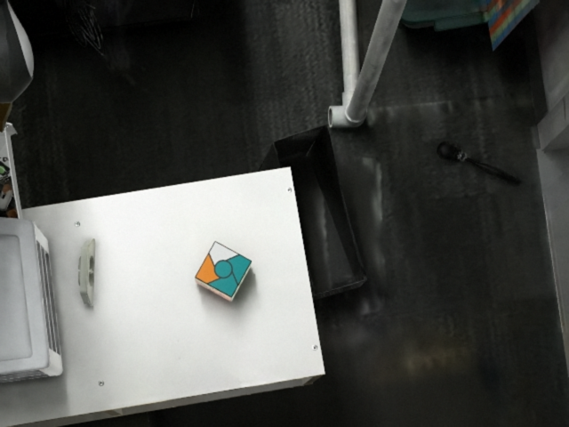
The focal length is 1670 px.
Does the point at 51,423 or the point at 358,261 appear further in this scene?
the point at 358,261

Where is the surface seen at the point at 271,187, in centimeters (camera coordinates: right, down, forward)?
(-1.8, -3.7, 236.0)

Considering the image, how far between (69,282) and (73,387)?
14.5cm

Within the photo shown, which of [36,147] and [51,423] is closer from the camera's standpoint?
[51,423]

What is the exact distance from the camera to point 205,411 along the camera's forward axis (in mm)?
3093

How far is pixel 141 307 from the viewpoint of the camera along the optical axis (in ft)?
7.634

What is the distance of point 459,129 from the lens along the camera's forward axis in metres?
3.188

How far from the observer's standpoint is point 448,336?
10.272ft

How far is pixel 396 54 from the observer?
3204 mm

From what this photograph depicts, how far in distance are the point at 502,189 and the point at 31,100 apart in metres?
0.907

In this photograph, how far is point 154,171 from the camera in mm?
3153

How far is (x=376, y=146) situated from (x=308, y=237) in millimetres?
219

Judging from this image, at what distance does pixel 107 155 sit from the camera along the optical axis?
315.4 cm

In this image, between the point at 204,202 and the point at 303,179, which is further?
the point at 303,179

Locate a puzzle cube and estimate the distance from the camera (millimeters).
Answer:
(218, 269), 2281 millimeters

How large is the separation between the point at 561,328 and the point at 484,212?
26.2 cm

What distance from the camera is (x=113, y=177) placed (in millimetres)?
3149

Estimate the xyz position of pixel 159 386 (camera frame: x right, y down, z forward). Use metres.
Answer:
(-0.172, 0.239, 2.312)
